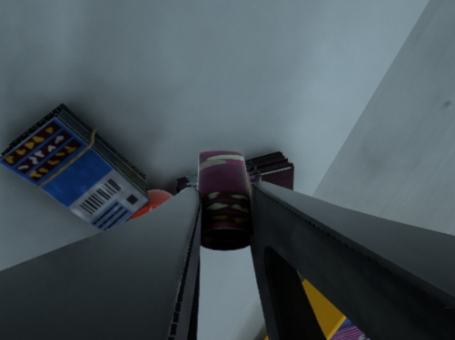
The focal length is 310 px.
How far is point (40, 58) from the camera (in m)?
0.112
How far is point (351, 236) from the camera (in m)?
0.033
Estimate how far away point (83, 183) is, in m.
0.117
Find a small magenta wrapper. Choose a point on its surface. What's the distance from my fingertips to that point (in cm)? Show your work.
Where the fingertips would meet: pixel (224, 205), depth ~ 8.2 cm
Small magenta wrapper: pixel (219, 223), depth ~ 7.2 cm
Forward = object depth - fingertip depth = 7.2 - 8.2 = -1.0 cm
Right of the fingertips ~ -0.2 cm
Down from the fingertips ~ 0.3 cm
Distance = sqrt(forward**2 + right**2 + down**2) = sqrt((-1.0)**2 + (-0.2)**2 + 0.3**2) = 1.1 cm
